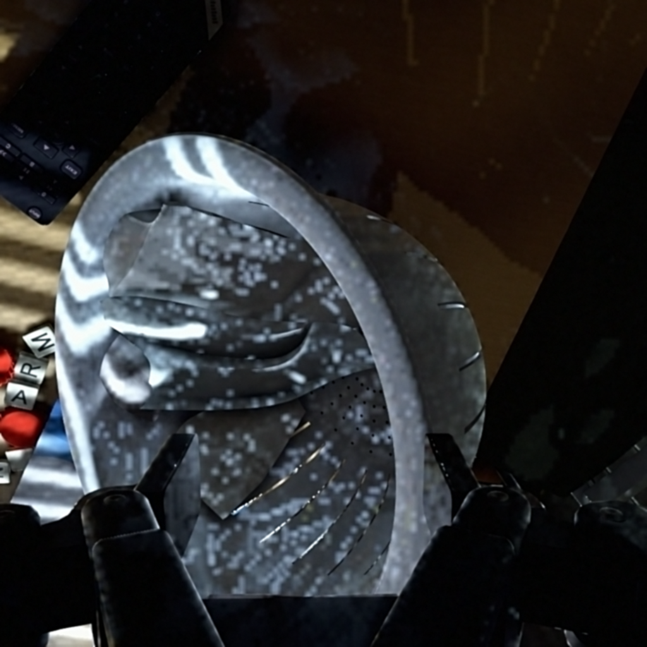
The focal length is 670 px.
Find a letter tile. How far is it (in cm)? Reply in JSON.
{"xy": [23, 396], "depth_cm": 44.3}
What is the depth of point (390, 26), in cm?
38.8
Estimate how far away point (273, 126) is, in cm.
40.2
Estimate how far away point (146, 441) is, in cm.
41.7
